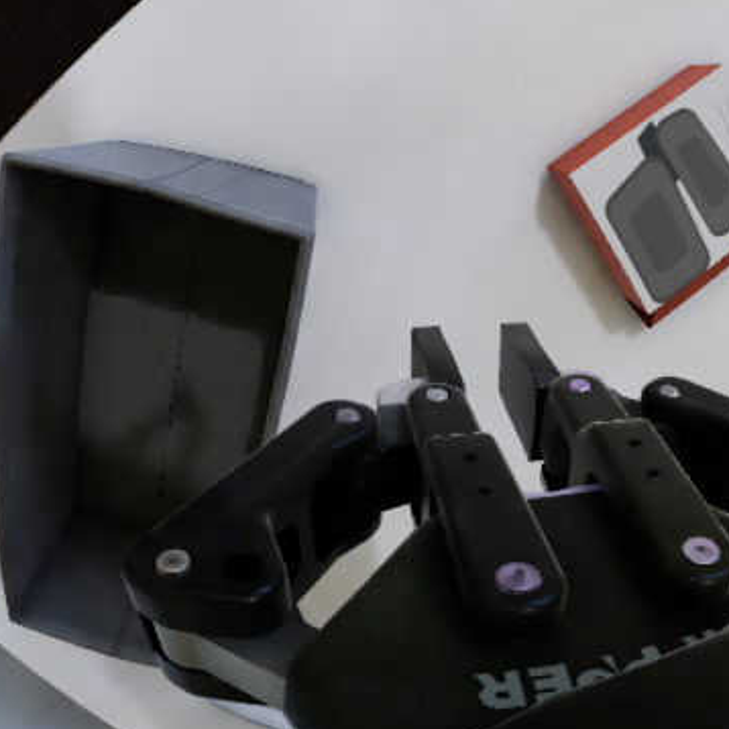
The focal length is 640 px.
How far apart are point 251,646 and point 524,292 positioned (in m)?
0.361

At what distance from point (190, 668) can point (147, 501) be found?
1.298ft

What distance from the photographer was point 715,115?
326 mm

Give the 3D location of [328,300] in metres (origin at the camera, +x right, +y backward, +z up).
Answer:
(-0.023, -0.407, 0.041)

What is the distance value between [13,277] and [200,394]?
0.170 meters

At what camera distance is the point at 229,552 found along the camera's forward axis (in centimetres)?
8.7

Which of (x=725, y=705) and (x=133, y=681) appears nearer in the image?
(x=725, y=705)

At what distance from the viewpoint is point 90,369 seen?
413 mm

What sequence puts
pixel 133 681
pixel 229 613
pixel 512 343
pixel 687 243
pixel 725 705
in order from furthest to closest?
1. pixel 133 681
2. pixel 687 243
3. pixel 512 343
4. pixel 229 613
5. pixel 725 705

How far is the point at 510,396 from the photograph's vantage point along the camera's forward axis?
16.3 cm

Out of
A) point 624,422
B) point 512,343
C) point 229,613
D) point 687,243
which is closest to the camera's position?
point 229,613

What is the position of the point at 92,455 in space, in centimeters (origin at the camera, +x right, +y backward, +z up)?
(-19.8, -43.9, -7.0)

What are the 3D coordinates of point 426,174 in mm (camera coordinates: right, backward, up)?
(38, -378, 116)

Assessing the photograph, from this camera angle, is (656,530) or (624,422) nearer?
(656,530)

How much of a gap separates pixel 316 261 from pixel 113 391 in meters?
0.168

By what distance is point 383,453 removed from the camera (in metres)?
0.121

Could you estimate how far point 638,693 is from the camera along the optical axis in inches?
1.52

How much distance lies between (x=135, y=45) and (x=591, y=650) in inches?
15.26

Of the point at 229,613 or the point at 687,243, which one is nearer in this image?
the point at 229,613

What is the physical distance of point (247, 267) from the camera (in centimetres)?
39.1

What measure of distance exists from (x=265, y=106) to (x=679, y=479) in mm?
336

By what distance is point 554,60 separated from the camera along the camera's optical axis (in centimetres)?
35.2

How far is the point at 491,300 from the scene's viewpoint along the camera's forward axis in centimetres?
41.2
